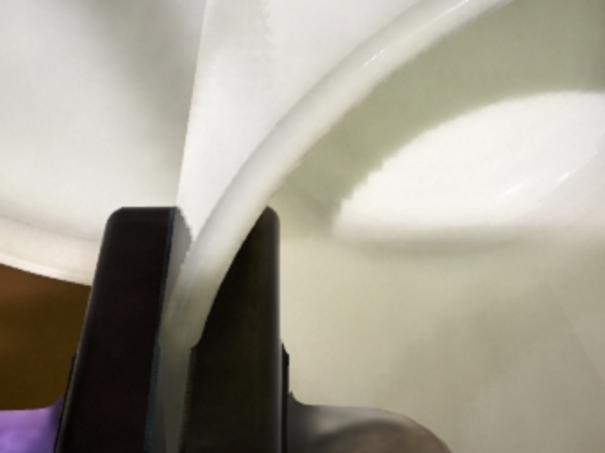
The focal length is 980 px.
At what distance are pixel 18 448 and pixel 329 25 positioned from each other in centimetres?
3.8

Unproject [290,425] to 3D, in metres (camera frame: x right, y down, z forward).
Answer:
(-0.001, 0.015, 0.073)

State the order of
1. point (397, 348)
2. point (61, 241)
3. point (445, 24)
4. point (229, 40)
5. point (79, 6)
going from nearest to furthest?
point (445, 24) → point (229, 40) → point (397, 348) → point (79, 6) → point (61, 241)

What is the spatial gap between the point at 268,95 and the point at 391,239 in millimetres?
103

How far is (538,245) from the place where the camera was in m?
0.172

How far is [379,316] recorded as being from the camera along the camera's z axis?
158 millimetres

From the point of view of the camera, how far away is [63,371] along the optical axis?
30.5 cm

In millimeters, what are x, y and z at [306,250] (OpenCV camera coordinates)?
(1, 4, 161)

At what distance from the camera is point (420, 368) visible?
5.93 inches

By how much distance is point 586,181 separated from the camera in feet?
0.568

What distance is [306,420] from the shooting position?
0.241 feet

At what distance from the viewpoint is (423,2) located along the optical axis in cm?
6.4

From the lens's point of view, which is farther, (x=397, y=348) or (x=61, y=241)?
(x=61, y=241)

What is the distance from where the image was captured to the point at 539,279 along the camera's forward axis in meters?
0.166

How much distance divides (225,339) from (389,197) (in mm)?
103

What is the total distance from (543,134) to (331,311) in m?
0.053

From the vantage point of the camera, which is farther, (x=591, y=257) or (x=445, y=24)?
(x=591, y=257)

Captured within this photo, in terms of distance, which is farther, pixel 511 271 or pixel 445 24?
pixel 511 271

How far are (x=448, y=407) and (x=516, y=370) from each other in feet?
0.046

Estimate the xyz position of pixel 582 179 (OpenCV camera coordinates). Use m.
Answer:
(0.049, -0.008, 0.174)

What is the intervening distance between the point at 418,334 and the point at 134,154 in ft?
0.398

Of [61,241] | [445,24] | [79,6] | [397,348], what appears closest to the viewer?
[445,24]

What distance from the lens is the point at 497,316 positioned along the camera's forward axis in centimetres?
16.2
